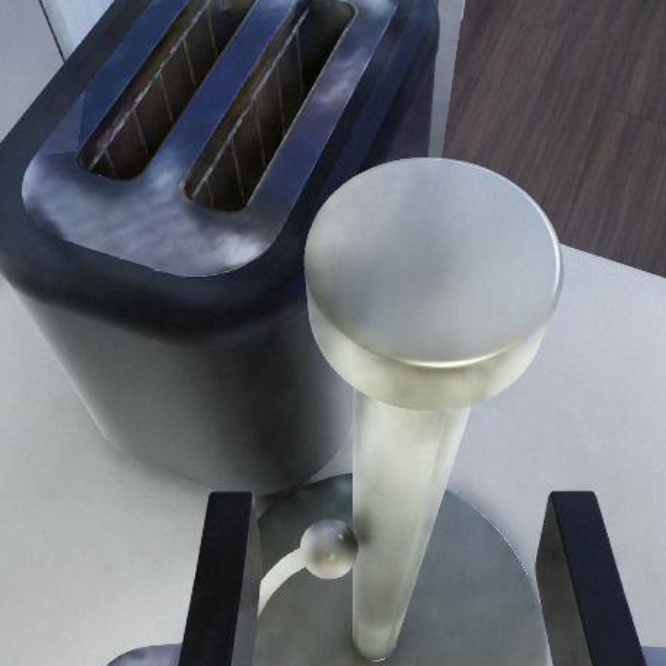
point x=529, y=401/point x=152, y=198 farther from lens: point x=529, y=401
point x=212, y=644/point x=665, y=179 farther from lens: point x=665, y=179
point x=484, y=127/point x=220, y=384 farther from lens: point x=484, y=127
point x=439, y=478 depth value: 16.0 cm
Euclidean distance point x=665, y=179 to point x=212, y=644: 181.9 cm
